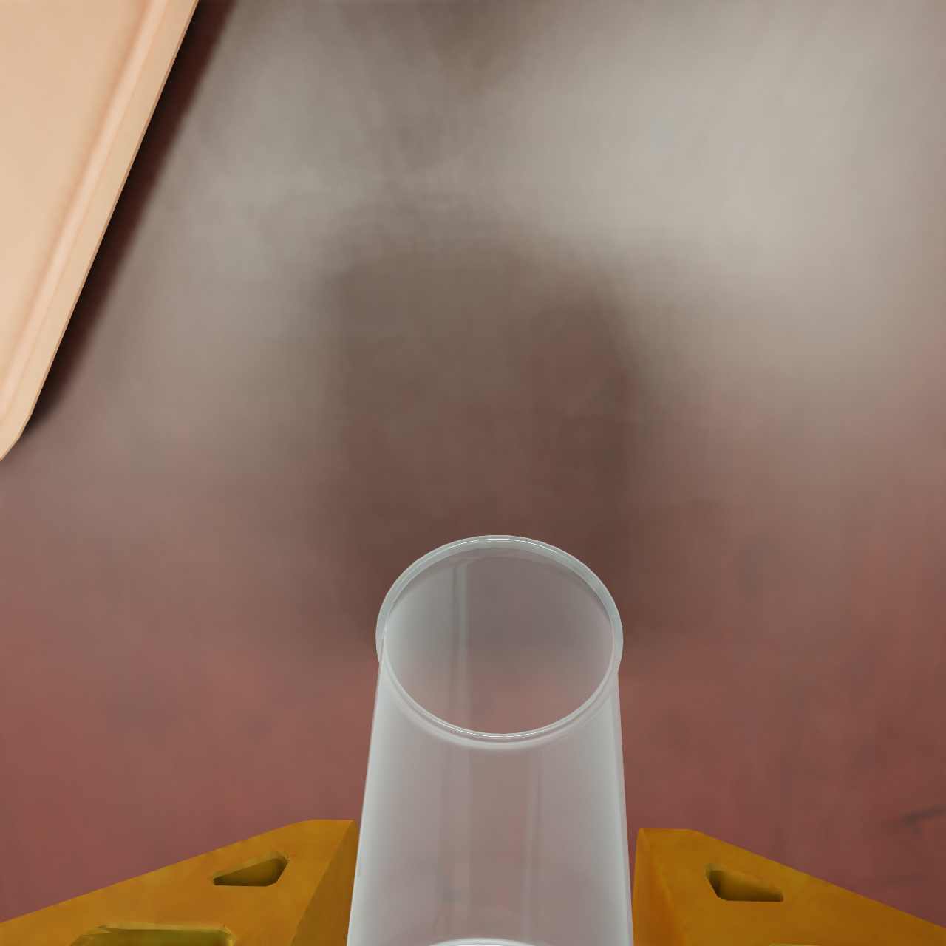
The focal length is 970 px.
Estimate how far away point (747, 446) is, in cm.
14.8
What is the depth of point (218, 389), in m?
0.147
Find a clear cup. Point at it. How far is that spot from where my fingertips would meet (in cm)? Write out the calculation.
Where the fingertips would meet: pixel (491, 866), depth ≈ 9.1 cm
Clear cup: pixel (527, 842), depth ≈ 7.9 cm
Ahead = object depth - fingertip depth = 7.9 - 9.1 = -1.2 cm
Right of the fingertips ≈ 0.3 cm
Down from the fingertips ≈ -0.7 cm
Total distance = √(ahead² + right² + down²) = √((-1.2)² + 0.3² + (-0.7)²) = 1.4 cm
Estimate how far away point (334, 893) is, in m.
0.082
